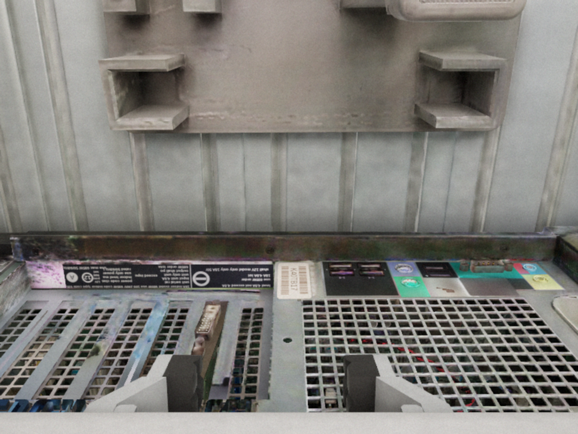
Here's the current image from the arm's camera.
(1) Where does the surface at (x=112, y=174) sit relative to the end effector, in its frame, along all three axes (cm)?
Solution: 9.7 cm left, 5.5 cm up and 12.4 cm forward, gripper frame.
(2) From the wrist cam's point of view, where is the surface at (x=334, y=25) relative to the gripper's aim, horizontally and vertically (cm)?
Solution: Roughly 2.8 cm right and 13.3 cm up.
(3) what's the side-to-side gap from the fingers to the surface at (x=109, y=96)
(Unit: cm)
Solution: Approximately 7.5 cm left.
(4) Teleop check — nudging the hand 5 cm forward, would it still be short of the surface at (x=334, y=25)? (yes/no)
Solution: yes
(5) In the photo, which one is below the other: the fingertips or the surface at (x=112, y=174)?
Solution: In the photo, the fingertips are below the surface at (x=112, y=174).
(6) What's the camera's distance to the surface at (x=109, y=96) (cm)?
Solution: I'd say 21.8 cm.
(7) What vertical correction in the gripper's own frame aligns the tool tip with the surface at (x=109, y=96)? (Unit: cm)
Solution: The gripper's vertical error to the surface at (x=109, y=96), expressed in its own frame, is 9.7 cm up.
